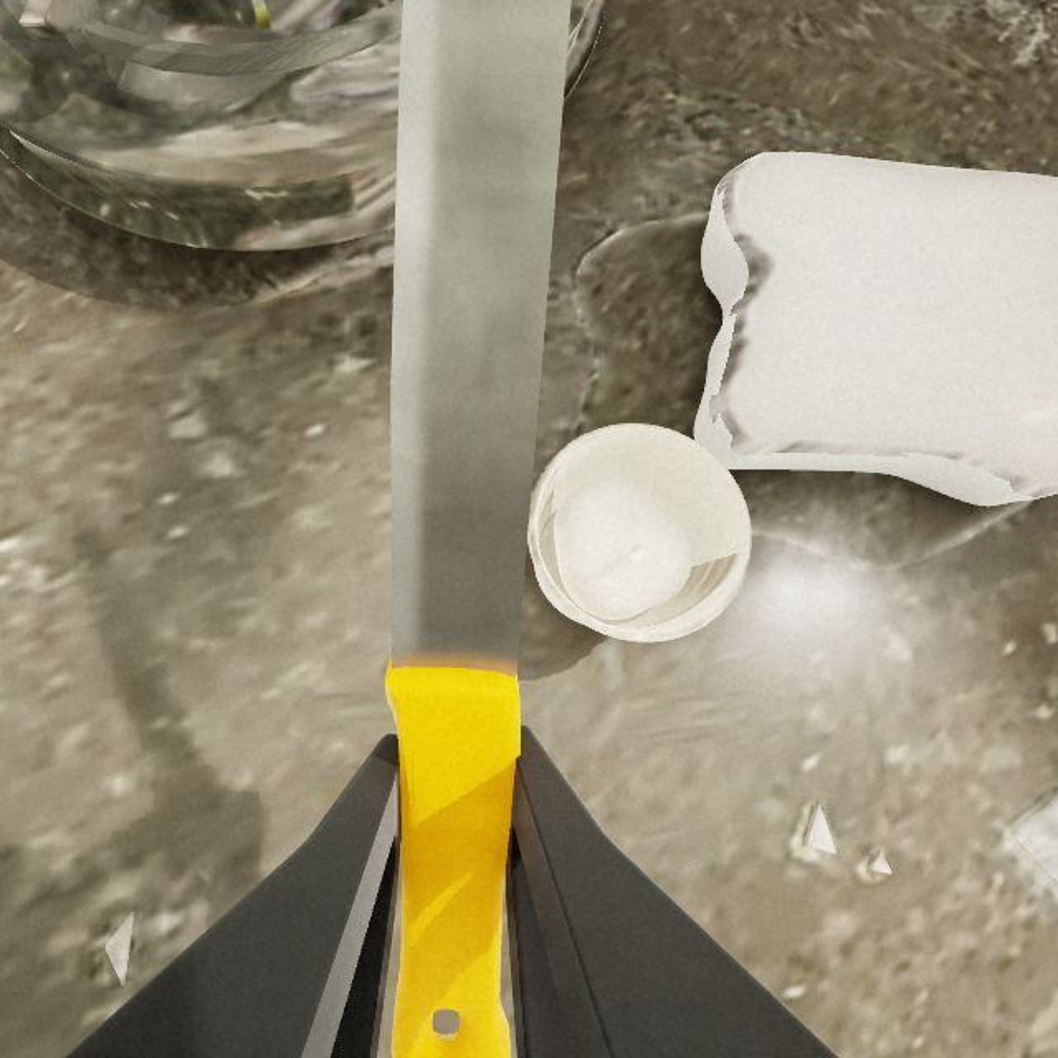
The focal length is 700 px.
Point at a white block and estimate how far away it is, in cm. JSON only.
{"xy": [835, 318], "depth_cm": 22.1}
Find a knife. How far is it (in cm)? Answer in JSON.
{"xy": [453, 280], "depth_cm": 7.1}
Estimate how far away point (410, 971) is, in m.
0.115
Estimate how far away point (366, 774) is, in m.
0.094
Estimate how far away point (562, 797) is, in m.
0.084
